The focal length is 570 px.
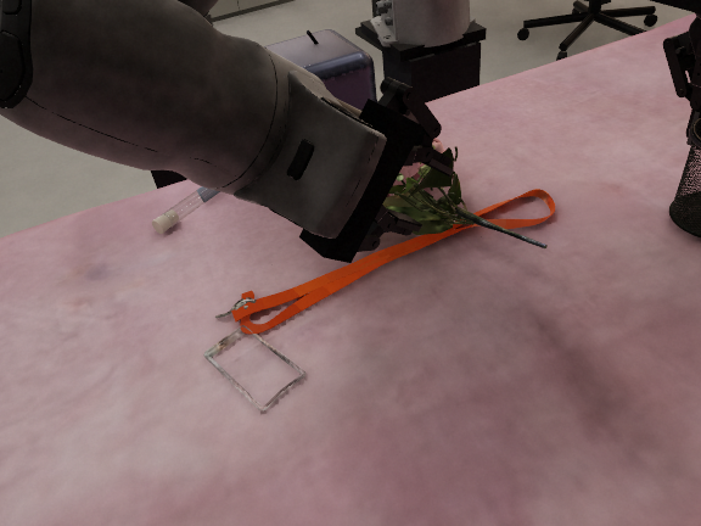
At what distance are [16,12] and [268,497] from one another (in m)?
0.350

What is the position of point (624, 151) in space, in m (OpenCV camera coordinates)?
(0.337, -0.137, 0.726)

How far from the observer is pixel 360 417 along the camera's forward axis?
1.536ft

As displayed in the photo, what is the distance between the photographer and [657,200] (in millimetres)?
645

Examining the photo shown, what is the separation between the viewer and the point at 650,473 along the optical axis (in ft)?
1.328

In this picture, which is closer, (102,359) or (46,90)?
(46,90)

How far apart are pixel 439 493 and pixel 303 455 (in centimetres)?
10.7

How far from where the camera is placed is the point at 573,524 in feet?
1.256

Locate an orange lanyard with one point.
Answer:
(374, 259)

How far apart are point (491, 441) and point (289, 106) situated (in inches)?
11.54

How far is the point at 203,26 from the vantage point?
0.273 m

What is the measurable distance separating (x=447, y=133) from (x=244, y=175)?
21.84 inches

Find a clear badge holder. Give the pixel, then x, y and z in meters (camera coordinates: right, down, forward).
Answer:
(267, 375), at (-0.076, 0.101, 0.509)

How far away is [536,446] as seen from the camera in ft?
1.425

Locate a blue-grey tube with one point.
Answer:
[178, 212]

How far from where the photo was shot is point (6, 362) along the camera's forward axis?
0.558 metres

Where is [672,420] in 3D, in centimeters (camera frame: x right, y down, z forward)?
(23.7, 11.6, 43.7)

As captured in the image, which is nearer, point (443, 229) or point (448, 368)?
point (448, 368)

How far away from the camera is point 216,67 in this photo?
272mm

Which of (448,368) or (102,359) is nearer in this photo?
(448,368)
